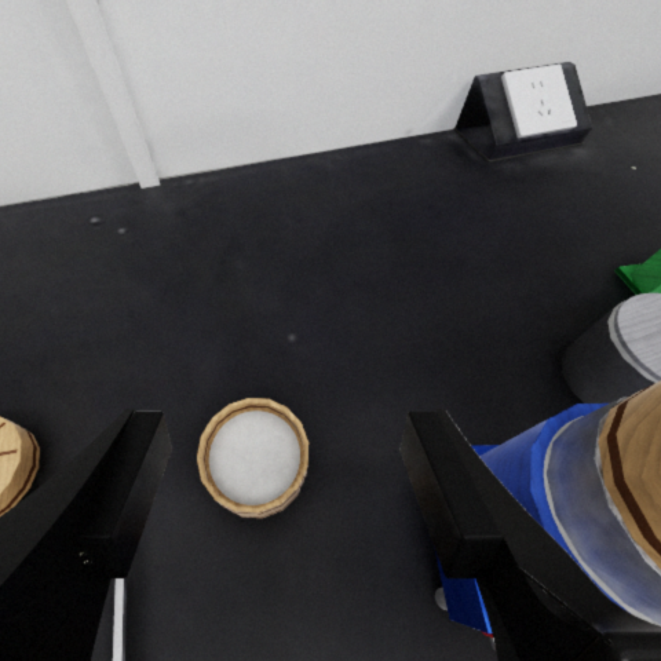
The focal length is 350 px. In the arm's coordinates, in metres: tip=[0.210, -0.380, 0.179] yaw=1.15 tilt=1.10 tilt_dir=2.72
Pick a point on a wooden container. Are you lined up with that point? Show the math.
Wooden container: pixel (255, 442)
Spot straight below the gripper: (287, 487)
Offset right in the image ≈ -0.022 m
Offset up in the image ≈ 0.030 m
Image right, in the arm's axes = (cos(yaw), sin(yaw)) = (cos(1.15), sin(1.15)) = (0.408, 0.913)
Image up, in the arm's axes = (-sin(yaw), cos(yaw)) = (-0.913, 0.408)
Move = offset right * image right + offset up * image up = -0.022 * (0.408, 0.913) + 0.030 * (-0.913, 0.408) = (-0.036, -0.008) m
New position = tip + move = (0.210, -0.380) + (-0.036, -0.008) = (0.174, -0.388) m
Length of the move = sqrt((-0.036)^2 + (-0.008)^2) = 0.037 m
Lined up (within 0.02 m)? 0.037 >= 0.02, so no
